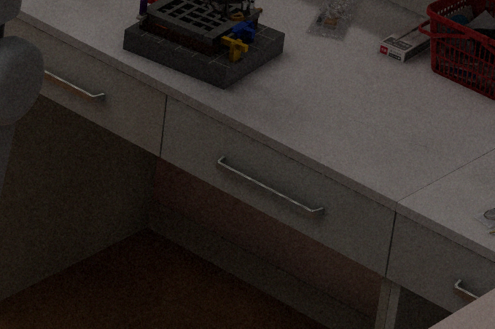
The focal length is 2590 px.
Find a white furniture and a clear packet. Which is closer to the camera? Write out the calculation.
White furniture: at (350, 225), depth ≈ 426.5 cm
Clear packet: at (335, 3), depth ≈ 475.4 cm
Depths: 426.5 < 475.4
Closer: white furniture
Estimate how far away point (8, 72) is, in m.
4.042
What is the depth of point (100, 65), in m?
4.561
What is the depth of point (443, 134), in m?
4.389
